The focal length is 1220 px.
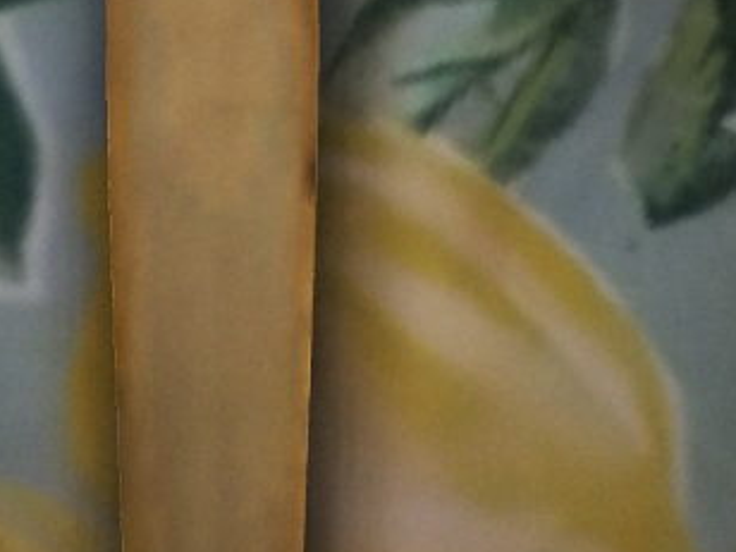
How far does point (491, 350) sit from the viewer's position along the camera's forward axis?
0.527 ft

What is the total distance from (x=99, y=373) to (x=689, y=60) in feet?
0.29

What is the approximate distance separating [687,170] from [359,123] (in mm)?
44

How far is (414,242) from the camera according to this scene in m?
0.16

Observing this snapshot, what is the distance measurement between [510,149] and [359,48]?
2.4cm

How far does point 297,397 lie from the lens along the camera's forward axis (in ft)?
0.48

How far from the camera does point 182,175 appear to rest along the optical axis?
0.15 m

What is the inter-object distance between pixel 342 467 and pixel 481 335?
0.082 feet

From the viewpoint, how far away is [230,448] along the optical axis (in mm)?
147

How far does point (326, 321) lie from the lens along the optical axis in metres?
0.16

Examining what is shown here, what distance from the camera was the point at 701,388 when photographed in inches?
6.41

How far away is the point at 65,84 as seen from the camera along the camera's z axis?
15.9 cm

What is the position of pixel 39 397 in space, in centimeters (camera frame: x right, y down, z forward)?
(-4.2, 1.6, 15.4)

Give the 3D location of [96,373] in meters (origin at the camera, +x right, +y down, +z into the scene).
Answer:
(-0.035, 0.013, 0.155)

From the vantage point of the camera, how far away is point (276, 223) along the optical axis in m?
0.15

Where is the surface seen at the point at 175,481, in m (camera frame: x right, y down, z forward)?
(-0.023, 0.025, 0.146)
